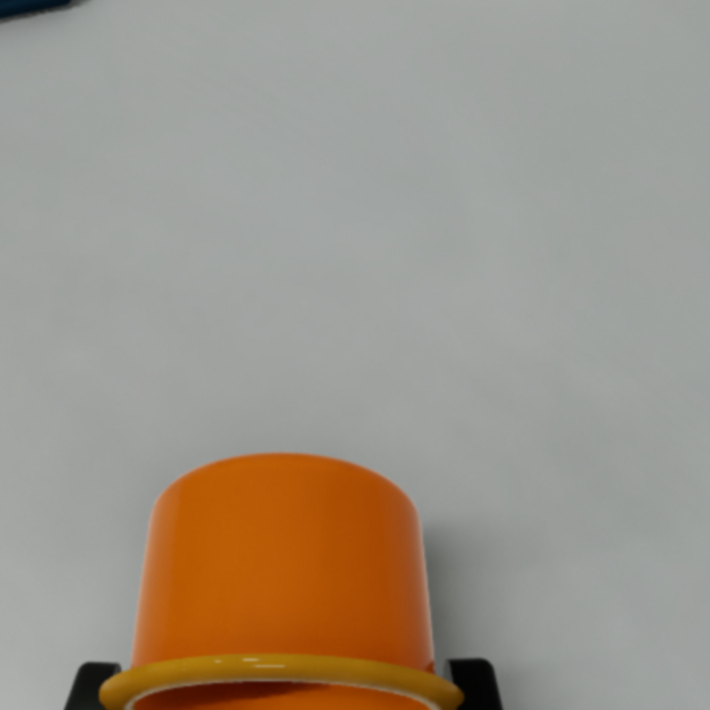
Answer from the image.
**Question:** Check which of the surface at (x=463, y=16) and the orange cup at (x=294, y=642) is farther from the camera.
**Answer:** surface at (x=463, y=16)

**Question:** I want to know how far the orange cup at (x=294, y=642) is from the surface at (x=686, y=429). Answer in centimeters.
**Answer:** 12.0

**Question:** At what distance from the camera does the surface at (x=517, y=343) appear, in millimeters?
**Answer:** 183

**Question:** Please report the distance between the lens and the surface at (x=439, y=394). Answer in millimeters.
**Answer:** 177

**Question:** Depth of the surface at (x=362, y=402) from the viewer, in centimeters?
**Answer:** 17.5

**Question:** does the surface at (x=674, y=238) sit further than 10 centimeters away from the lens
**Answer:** yep

